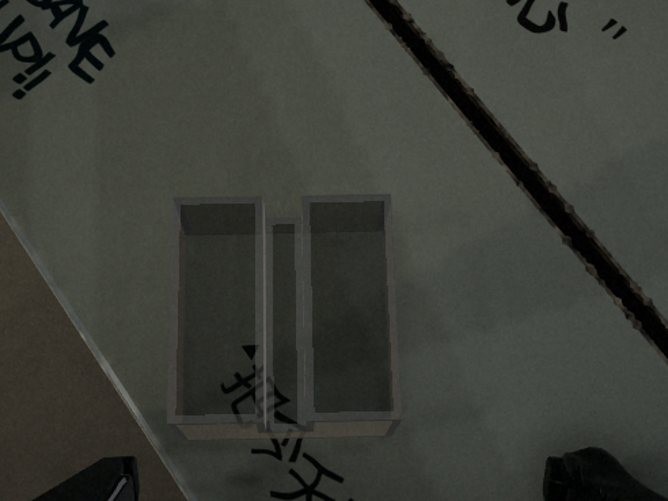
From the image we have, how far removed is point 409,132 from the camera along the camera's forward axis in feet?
0.471

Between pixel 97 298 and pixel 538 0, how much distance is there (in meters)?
0.080

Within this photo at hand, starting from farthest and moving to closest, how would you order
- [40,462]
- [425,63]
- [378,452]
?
[425,63]
[40,462]
[378,452]

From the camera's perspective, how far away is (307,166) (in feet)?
0.464

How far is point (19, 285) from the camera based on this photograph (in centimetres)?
28.3

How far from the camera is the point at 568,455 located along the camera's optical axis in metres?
0.107

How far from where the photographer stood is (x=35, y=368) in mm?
275

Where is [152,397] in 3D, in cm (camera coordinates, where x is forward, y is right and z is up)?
(13.1, -2.4, -2.0)

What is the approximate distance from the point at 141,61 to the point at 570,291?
2.81 inches

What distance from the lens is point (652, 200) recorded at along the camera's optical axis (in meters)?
0.141

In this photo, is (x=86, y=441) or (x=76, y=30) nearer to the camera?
(x=76, y=30)

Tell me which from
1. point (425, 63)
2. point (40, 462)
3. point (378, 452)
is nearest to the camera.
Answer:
point (378, 452)

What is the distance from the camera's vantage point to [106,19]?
0.487ft

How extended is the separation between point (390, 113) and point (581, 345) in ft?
0.142

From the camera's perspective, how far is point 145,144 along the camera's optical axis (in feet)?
0.467

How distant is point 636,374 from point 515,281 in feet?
0.066

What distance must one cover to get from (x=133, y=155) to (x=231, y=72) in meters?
0.019

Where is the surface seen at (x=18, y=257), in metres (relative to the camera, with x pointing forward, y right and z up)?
(0.285, -0.093, -0.002)

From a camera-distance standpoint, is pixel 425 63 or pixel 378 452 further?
pixel 425 63

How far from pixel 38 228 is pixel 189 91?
30 mm

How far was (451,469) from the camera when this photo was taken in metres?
0.129

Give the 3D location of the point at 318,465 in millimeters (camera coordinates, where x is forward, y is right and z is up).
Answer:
(128, -2, -28)
